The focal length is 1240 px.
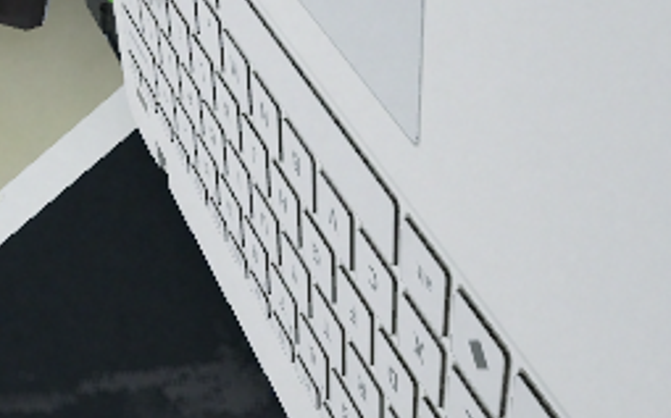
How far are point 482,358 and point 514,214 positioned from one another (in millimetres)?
30

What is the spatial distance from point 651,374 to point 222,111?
172mm

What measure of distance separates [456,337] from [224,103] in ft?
0.384

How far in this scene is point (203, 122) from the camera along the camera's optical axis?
314 mm

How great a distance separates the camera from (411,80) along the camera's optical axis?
180 mm

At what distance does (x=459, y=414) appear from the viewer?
197 millimetres

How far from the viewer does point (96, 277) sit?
0.396 m

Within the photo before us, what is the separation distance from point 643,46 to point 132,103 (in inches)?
12.05

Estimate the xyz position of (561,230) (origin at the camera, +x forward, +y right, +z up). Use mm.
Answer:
(148, 27, -3)

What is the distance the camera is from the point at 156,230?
393mm

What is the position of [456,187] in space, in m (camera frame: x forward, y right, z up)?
(0.175, 0.017, 0.003)

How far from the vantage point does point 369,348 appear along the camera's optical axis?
23.2 cm

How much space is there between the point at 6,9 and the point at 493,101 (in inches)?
7.38

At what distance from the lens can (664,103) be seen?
0.121 meters

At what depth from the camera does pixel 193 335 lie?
14.38 inches

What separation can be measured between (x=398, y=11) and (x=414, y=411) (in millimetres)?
76

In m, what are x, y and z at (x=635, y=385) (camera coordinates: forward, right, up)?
(0.142, 0.035, -0.020)

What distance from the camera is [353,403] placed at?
10.02 inches
